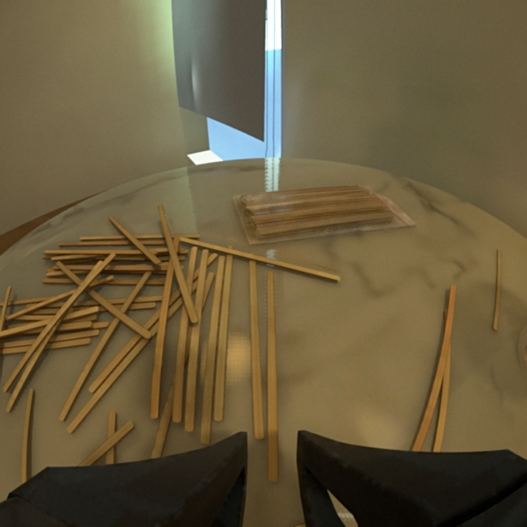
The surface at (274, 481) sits nine centimetres from the camera.
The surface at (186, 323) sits fifteen centimetres from the camera.
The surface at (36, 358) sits twelve centimetres from the camera.
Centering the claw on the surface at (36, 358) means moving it fifteen centimetres to the left and one centimetre up.
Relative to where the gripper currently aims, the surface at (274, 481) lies zero centimetres to the right and three centimetres down.
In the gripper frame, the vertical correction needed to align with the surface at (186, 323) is four centimetres up.
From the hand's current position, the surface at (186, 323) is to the left.
